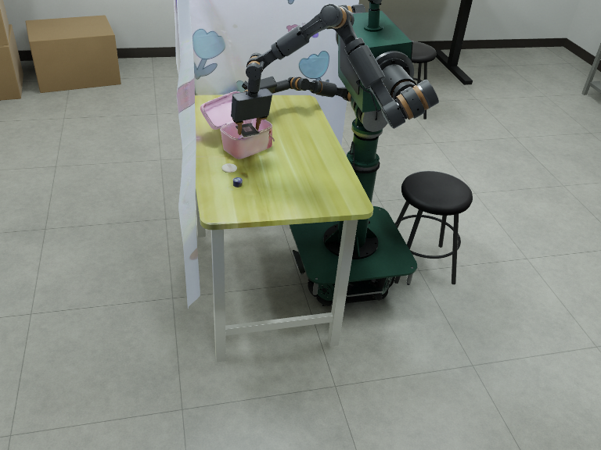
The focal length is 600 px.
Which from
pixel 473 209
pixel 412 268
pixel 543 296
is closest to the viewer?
pixel 412 268

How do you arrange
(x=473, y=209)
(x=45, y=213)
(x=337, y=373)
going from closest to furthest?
(x=337, y=373), (x=45, y=213), (x=473, y=209)

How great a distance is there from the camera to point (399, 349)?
2.553m

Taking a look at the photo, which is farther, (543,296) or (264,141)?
(543,296)

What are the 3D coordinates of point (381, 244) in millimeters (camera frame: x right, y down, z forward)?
(369, 87, 2728)

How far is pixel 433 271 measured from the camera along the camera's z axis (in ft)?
9.742

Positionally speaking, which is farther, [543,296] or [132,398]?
[543,296]

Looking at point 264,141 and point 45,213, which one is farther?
point 45,213

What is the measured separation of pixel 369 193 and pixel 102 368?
129.2 cm

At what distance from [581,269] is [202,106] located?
2.083m

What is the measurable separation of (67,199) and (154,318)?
105.2 cm

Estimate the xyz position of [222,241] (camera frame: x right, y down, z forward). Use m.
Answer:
(-0.268, 0.058, 2.060)

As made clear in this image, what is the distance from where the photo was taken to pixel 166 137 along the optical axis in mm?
3839

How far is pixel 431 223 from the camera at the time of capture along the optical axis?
3.284m

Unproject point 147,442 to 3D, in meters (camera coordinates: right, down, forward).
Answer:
(-0.546, 0.778, 2.134)

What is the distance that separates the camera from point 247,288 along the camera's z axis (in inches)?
109.80

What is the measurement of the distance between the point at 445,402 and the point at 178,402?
103.6 centimetres

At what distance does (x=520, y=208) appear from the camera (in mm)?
3460

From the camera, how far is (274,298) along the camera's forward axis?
2747 millimetres

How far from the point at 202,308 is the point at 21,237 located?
104.4 cm

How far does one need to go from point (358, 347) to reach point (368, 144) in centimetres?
85.9

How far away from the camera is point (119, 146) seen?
3.719 m

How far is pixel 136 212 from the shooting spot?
319.9cm
